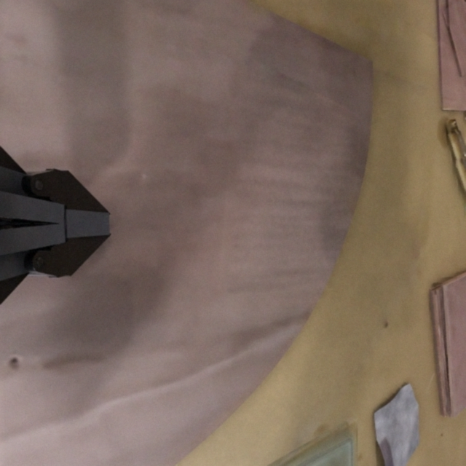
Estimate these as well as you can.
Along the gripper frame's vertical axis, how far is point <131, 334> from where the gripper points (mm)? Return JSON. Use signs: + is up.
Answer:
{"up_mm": -73}
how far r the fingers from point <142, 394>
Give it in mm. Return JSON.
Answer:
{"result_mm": 122}
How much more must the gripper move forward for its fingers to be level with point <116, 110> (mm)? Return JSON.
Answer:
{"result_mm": 28}
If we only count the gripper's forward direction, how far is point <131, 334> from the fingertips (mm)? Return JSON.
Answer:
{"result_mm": 33}
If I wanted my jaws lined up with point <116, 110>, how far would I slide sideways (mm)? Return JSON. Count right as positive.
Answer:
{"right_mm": 5}
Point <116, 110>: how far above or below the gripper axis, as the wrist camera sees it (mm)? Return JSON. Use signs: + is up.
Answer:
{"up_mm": 72}
